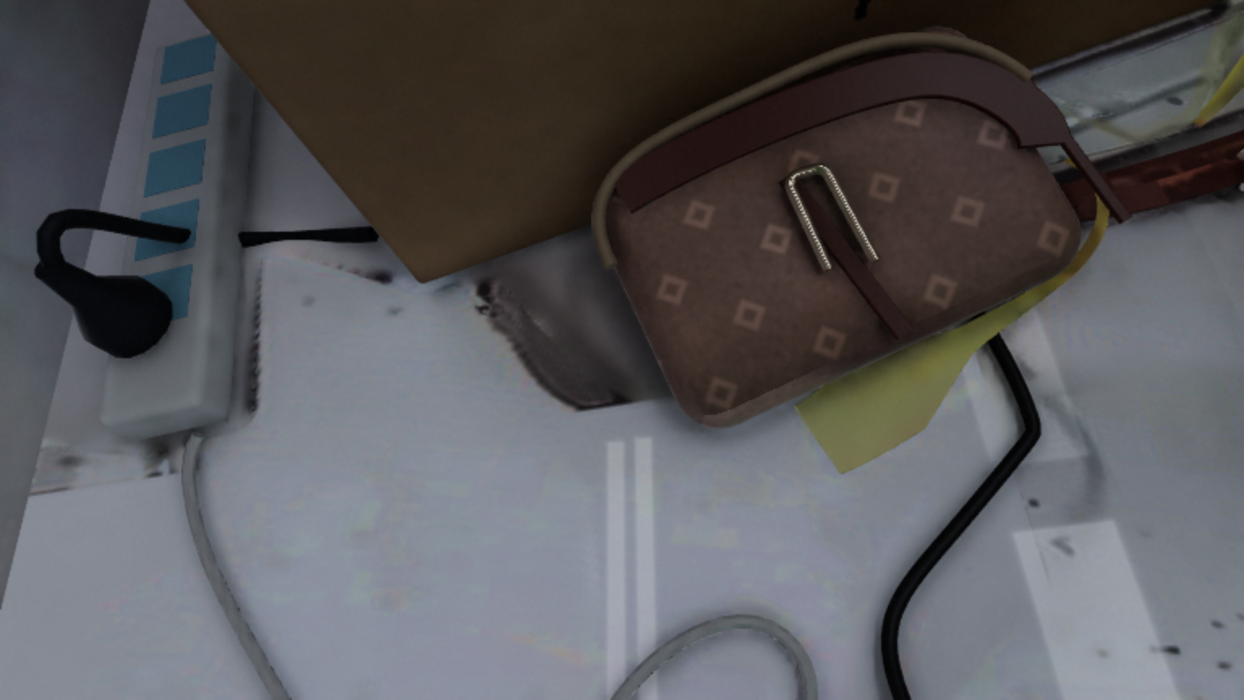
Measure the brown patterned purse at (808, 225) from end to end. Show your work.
Real size: about 18.9 cm
Edge pixels: (631, 307), (1059, 109)
Size in the image = sqrt((1059 - 631)^2 + (307 - 109)^2) = 472 px
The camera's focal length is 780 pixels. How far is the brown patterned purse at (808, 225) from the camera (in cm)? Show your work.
Depth = focal length * real size / size in the image = 780 * 18.9 / 472 = 31.2 cm
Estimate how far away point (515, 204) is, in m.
0.375
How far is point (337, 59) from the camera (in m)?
0.279
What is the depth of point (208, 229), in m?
0.419
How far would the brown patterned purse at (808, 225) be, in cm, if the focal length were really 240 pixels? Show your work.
Depth = focal length * real size / size in the image = 240 * 18.9 / 472 = 9.6 cm
